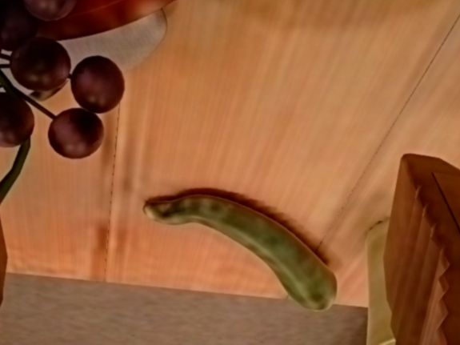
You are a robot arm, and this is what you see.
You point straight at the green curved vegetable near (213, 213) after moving 0.007 metres to the right and 0.160 metres down.
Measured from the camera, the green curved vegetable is 0.386 metres away.
